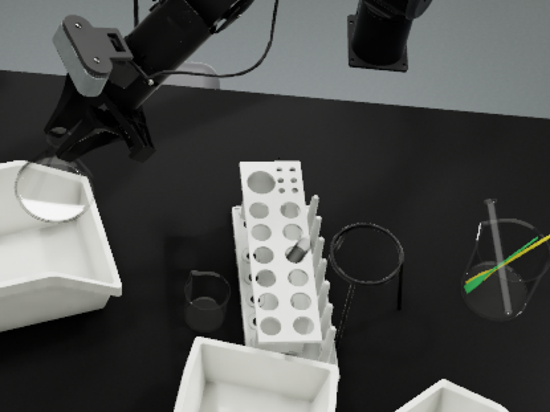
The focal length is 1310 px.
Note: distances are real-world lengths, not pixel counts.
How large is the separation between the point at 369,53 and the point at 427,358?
0.444 m

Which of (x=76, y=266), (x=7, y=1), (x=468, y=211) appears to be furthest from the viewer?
(x=7, y=1)

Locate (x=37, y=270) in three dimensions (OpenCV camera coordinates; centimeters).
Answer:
(-27.2, 7.4, 149.8)

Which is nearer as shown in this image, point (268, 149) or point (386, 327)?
point (386, 327)

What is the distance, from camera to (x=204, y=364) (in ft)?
4.669

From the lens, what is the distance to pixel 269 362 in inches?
55.27

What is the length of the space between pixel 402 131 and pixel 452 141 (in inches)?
2.58

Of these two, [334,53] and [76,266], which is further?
[334,53]

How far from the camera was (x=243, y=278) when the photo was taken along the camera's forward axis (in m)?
1.519

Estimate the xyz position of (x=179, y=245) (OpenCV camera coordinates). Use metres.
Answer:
(-0.112, 0.047, 1.543)

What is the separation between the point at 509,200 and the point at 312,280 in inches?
13.56

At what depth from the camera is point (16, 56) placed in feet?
8.588

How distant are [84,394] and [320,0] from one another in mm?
1552

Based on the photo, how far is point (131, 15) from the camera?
2.716m

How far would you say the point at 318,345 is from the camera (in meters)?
1.478

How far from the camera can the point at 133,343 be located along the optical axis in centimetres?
146.0

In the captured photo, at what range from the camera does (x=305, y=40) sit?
2.727 metres
